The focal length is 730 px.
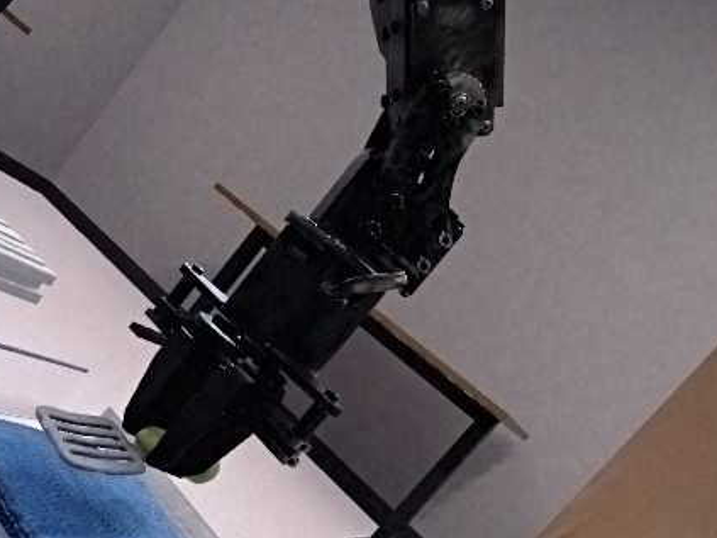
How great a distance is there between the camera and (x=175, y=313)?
0.30 metres

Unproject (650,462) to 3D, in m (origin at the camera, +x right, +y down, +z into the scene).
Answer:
(0.093, 0.066, 0.261)

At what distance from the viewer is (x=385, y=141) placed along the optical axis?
0.31 m

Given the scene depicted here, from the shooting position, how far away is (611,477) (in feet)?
0.86

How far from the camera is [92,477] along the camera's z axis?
0.983 feet

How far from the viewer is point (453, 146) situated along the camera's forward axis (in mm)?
271

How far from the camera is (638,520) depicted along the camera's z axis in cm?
25.6

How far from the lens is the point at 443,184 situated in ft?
0.89

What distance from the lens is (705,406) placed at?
0.26 meters

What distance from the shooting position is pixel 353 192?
0.27 metres
